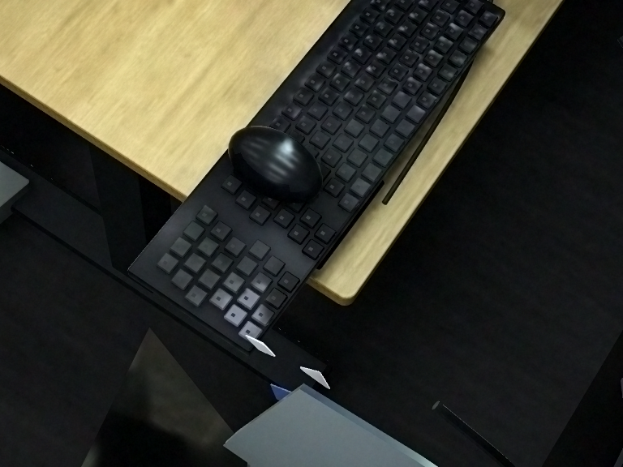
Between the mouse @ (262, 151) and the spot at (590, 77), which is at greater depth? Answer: the spot at (590, 77)
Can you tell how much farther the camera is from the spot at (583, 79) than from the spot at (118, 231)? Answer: 0.41 meters
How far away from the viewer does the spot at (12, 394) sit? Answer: 1.85 meters
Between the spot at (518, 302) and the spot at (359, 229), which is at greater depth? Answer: the spot at (518, 302)
